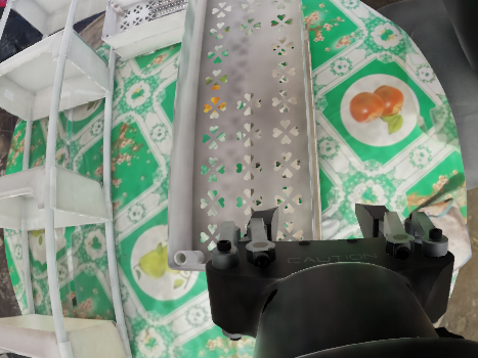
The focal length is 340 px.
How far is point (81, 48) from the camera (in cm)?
45.7
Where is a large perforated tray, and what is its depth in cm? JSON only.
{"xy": [183, 239], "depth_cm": 22.8}
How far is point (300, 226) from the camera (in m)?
0.24
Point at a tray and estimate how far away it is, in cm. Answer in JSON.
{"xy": [156, 27], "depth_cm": 49.9}
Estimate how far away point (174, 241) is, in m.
0.21
